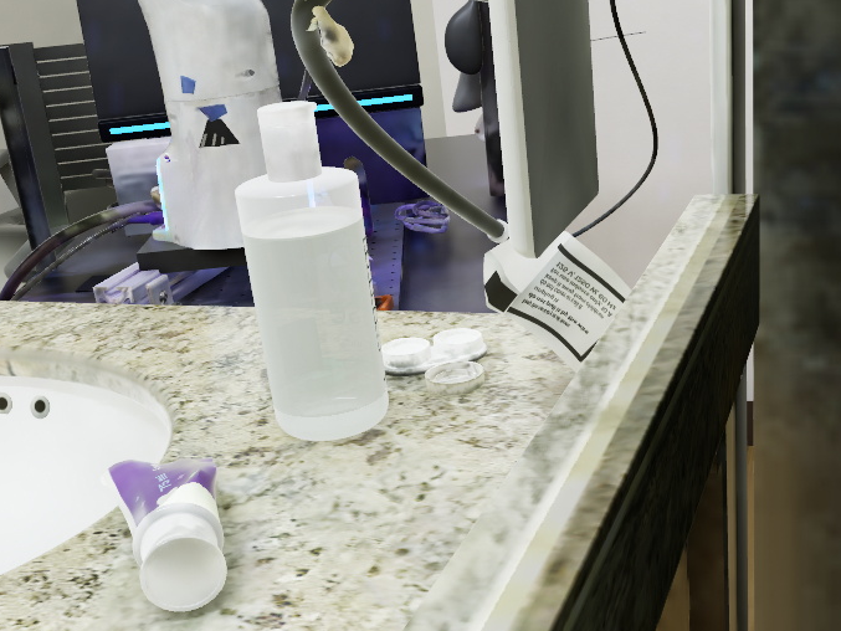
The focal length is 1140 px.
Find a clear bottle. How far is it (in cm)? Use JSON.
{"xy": [281, 209], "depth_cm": 51.5}
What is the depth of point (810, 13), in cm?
63.7
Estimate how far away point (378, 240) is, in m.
1.311
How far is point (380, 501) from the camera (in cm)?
50.3
